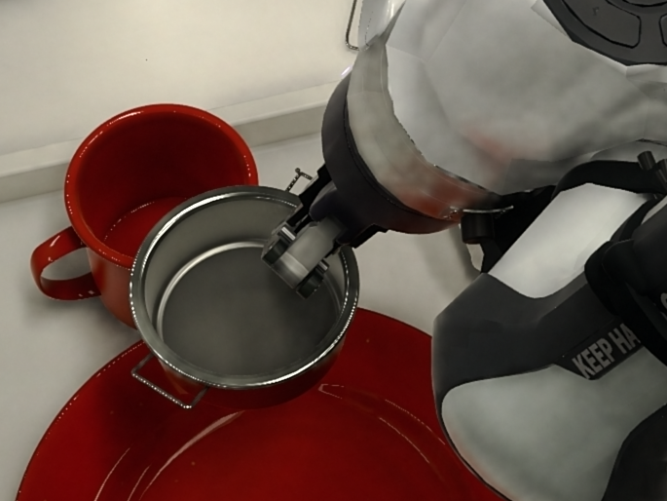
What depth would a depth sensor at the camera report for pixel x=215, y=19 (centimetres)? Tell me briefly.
Its depth is about 140 centimeters.

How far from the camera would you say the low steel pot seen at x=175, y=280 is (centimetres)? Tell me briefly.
The depth is 119 centimeters.

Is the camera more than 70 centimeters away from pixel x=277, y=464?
Yes.

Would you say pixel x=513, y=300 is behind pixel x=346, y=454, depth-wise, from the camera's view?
No.

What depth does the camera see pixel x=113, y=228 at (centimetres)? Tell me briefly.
133 centimeters from the camera.

